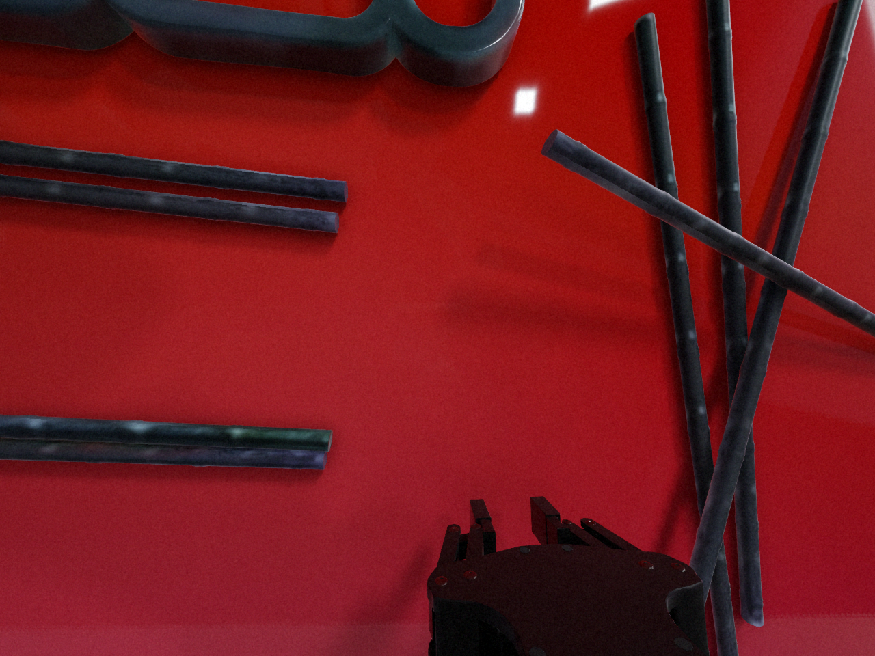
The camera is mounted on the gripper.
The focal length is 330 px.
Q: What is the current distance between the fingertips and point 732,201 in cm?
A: It measures 23.6 cm.
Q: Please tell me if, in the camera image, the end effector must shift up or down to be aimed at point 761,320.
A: That's a move up.
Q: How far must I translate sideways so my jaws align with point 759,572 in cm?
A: 17.7 cm to the right or so.
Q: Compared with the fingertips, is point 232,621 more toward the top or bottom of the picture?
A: Point 232,621 is closer to the bottom edge than the fingertips.
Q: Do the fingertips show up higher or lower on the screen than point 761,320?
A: The fingertips are lower in the image.
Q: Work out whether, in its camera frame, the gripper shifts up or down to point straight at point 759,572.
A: Down, in the camera frame.
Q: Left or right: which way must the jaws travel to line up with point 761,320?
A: Right for point 761,320.
